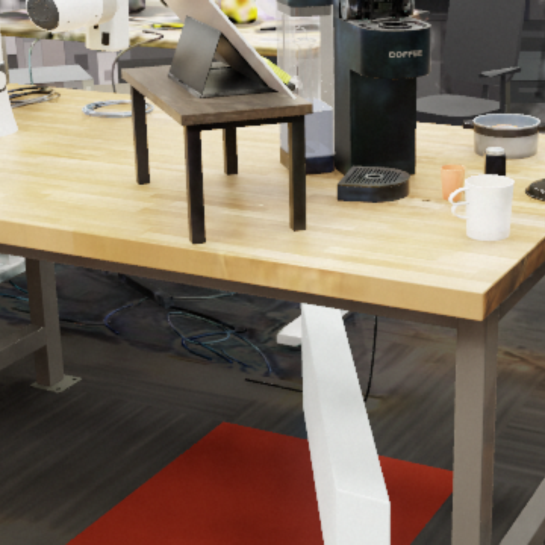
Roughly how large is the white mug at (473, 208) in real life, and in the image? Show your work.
Real size ~ 8.9 cm
Edges: (451, 208), (511, 208)
Apparent size = 511 - 451 = 60 px
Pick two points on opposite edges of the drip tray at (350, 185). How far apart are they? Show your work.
Real size ~ 12.1 cm
Edges: (337, 184), (410, 184)
Apparent size = 410 - 337 = 73 px
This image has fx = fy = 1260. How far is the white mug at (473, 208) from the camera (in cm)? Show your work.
Distance from the camera = focal length * real size / apparent size = 1260 * 8.9 / 60 = 186.9 cm
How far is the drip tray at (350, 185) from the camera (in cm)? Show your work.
Distance from the camera = focal length * real size / apparent size = 1260 * 12.1 / 73 = 208.8 cm
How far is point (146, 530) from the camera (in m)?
2.51
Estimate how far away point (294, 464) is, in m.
2.77
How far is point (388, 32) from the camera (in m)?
2.01
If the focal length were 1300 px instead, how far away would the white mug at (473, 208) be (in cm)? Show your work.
Distance from the camera = focal length * real size / apparent size = 1300 * 8.9 / 60 = 192.8 cm
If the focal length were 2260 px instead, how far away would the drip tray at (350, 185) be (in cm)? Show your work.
Distance from the camera = focal length * real size / apparent size = 2260 * 12.1 / 73 = 374.6 cm
